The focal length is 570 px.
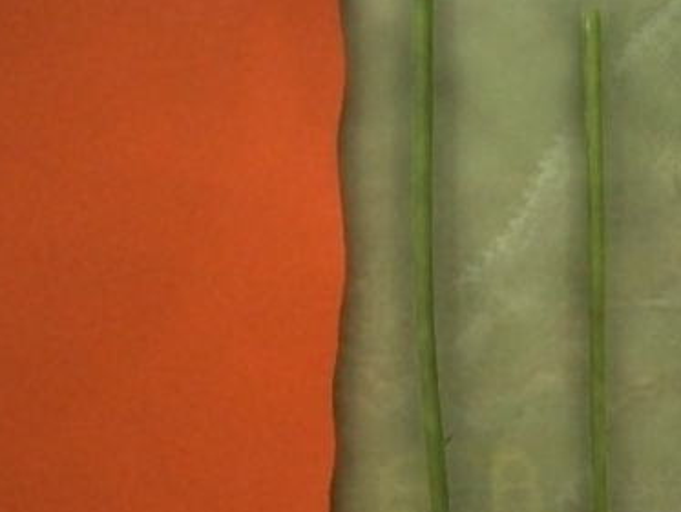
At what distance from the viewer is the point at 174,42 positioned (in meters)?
0.165

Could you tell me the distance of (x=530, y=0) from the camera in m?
0.151

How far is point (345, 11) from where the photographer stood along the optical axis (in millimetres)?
162

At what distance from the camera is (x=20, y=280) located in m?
0.176

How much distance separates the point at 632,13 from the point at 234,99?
0.348 ft

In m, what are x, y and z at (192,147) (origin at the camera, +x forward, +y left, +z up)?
(0.165, 0.035, 0.027)

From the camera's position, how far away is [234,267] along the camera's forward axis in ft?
0.528

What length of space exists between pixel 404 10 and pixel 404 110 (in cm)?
2.5

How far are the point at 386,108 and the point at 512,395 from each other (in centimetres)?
8.6

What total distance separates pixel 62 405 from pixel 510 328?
0.122 m

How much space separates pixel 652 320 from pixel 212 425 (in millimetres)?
124

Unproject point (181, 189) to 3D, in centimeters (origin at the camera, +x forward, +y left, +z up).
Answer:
(16.5, 3.8, 1.6)

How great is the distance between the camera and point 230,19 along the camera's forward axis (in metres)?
0.161

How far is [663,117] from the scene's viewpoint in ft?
0.470

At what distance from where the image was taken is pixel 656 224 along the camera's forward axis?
0.471 ft

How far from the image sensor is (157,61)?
167 millimetres

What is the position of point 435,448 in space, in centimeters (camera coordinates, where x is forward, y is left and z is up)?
(13.1, -2.3, -4.6)
